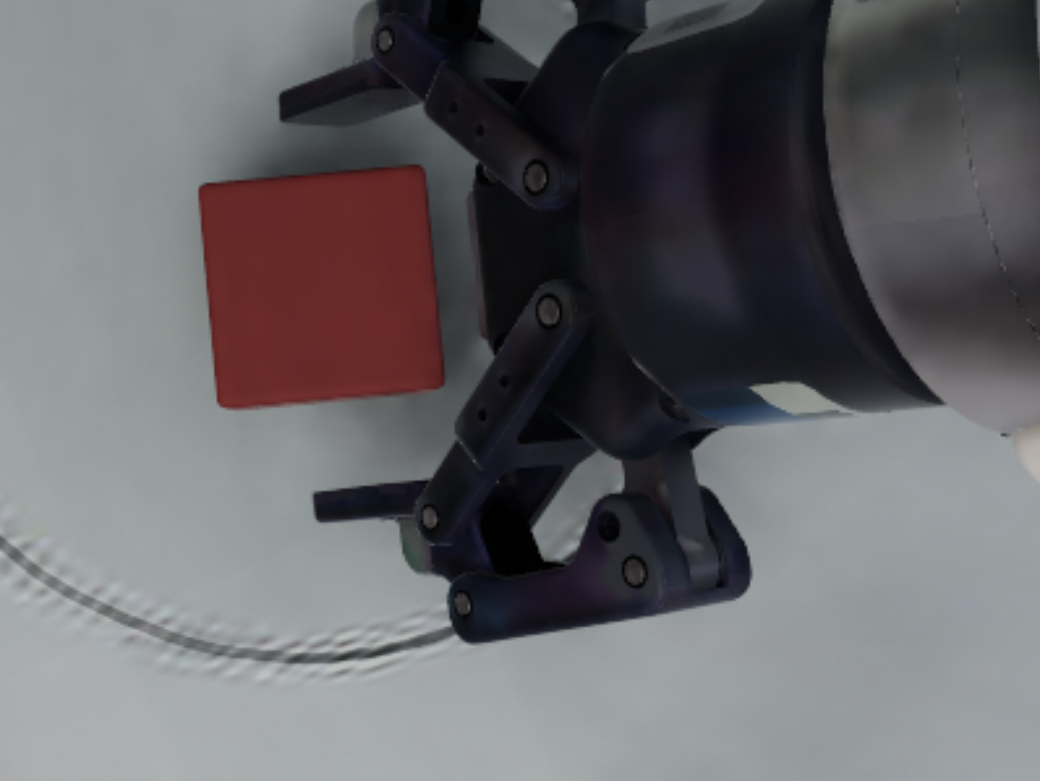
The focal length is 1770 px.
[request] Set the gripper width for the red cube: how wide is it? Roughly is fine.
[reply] 5 centimetres
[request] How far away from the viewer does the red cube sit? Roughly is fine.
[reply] 39 centimetres
